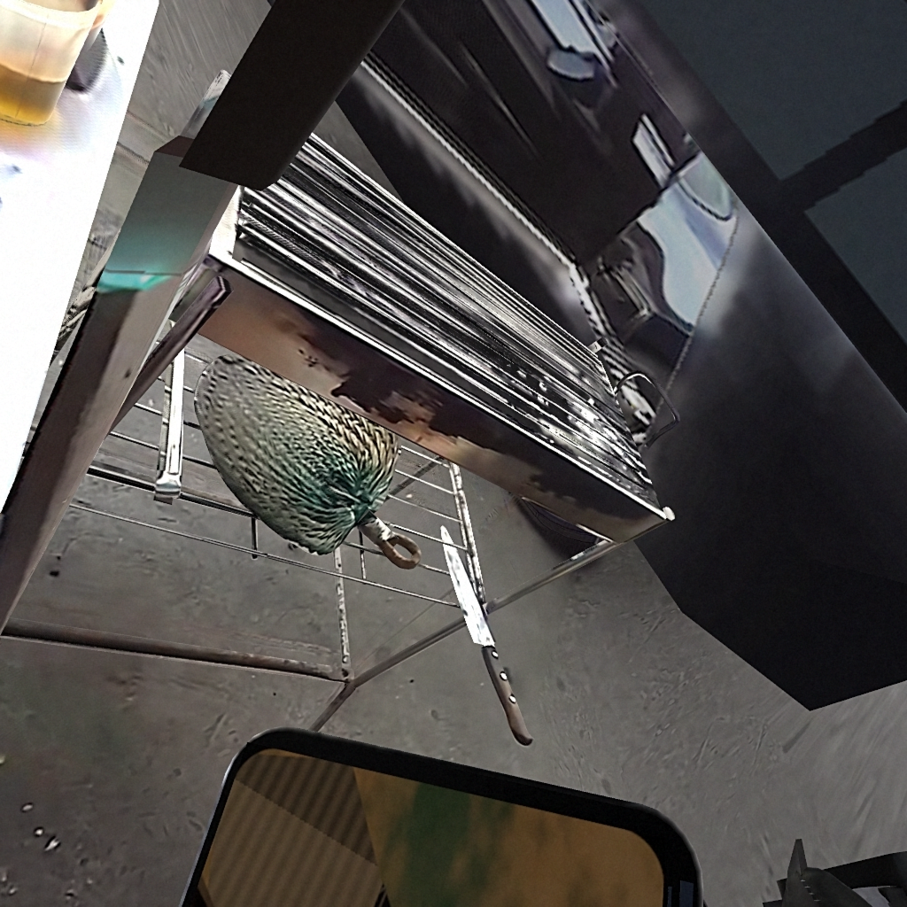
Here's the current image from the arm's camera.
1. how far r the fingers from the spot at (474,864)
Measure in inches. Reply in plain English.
0.4in from the fingertips.
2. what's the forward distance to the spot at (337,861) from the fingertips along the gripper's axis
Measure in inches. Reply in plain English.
That'd be 0.4in.
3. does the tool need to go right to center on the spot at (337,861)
No.
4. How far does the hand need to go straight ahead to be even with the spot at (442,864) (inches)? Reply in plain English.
0.4in forward.
